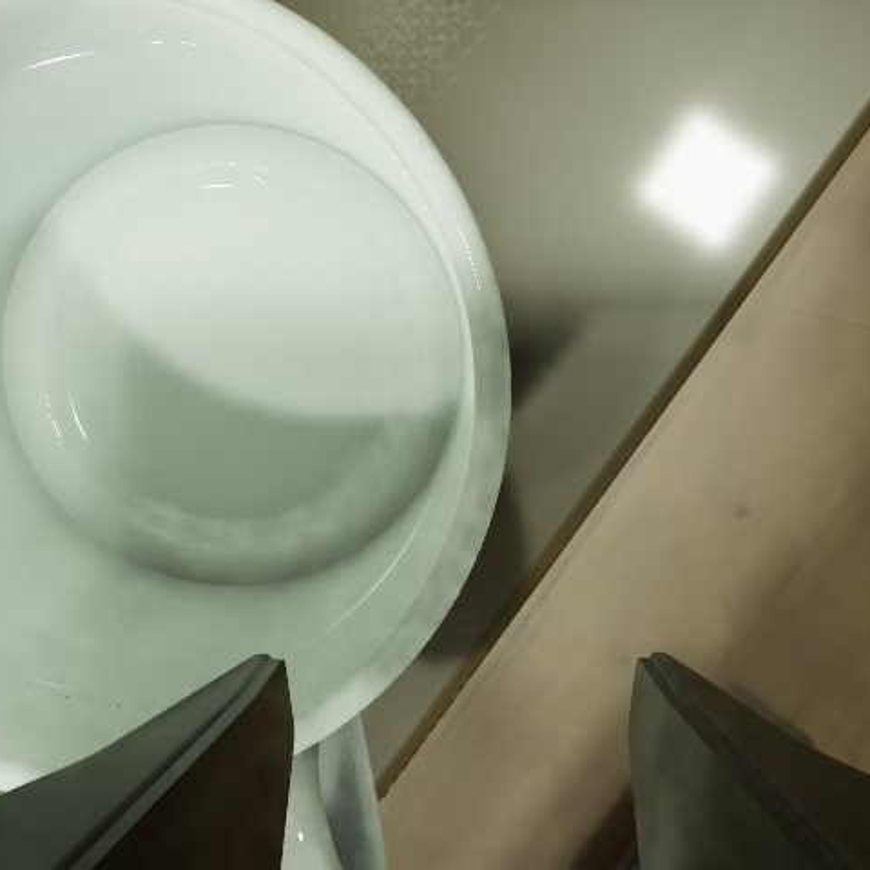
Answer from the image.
left or right of the jaws: point (729, 154)
Answer: right
How far forward, along the gripper's axis, is point (729, 154) from the tips of the jaws? Say it as you would aloud.
Answer: eleven centimetres
Must the end effector translate rightward to align with point (548, 173)? Answer yes or no.
Answer: yes
Along the viewing direction, how far away is point (548, 173)? Say it as you would aloud.
Answer: twenty-two centimetres
